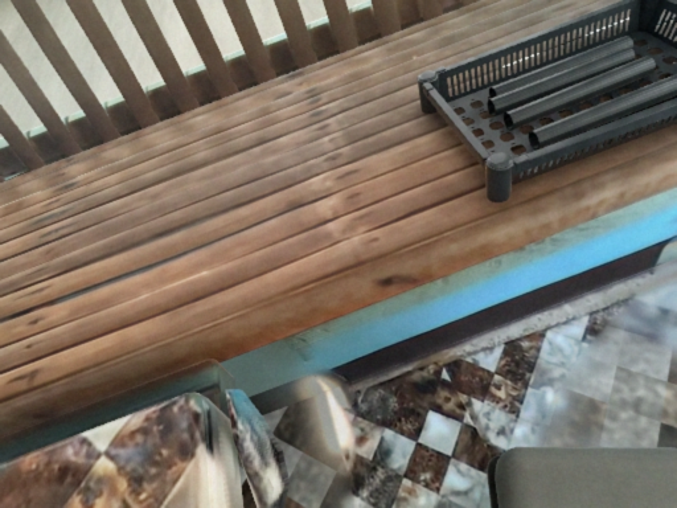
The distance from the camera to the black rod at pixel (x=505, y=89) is 44 centimeters.
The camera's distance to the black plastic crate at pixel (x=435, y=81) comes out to 45 centimeters.
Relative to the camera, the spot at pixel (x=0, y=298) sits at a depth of 46 centimeters.
